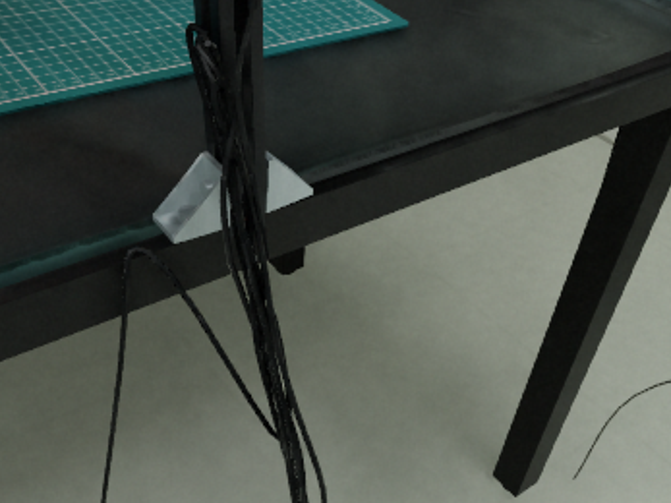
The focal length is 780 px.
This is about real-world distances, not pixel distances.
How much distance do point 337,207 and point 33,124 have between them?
0.520 feet

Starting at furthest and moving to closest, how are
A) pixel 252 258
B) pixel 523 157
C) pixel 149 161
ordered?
pixel 523 157 → pixel 149 161 → pixel 252 258

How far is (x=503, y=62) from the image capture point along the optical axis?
516mm

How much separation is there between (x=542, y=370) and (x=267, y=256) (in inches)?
29.05

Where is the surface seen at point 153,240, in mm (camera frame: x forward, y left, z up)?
(345, 79, 3)

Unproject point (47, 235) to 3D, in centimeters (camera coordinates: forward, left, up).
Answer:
(33.8, 12.2, 0.6)

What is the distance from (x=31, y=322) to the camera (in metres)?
0.318

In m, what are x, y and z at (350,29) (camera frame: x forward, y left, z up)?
(0.525, -0.010, 0.139)

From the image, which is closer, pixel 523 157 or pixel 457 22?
pixel 523 157

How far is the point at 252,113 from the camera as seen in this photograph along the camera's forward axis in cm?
33.2

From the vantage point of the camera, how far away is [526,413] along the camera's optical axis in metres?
1.030

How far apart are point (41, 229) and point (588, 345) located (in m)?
0.745

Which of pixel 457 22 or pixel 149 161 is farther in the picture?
pixel 457 22

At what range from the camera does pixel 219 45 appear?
0.307 metres

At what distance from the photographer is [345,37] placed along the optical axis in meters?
0.515

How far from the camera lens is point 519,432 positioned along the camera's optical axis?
1.055 m

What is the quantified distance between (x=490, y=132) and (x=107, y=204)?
21.4 cm

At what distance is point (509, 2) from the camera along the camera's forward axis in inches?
23.61

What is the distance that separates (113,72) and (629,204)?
0.556 meters

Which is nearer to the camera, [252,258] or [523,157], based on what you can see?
[252,258]

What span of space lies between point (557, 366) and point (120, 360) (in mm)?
718

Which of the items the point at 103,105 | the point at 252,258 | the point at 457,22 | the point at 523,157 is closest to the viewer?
the point at 252,258

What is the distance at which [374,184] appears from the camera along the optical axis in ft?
1.331
